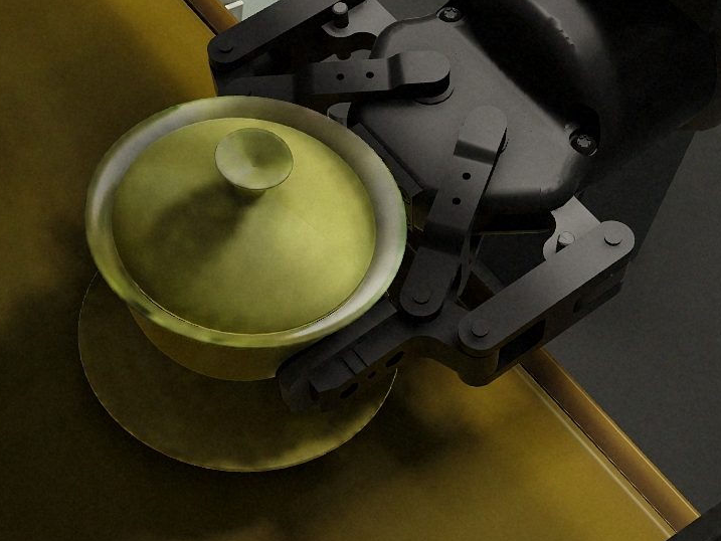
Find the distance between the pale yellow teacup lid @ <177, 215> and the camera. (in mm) 358mm
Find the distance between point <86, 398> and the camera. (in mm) 401mm
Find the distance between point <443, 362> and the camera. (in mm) 381mm
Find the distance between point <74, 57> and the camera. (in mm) 488mm
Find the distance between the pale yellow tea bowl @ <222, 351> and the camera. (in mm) 359mm
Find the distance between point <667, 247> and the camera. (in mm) 1384mm
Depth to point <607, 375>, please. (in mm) 1277mm
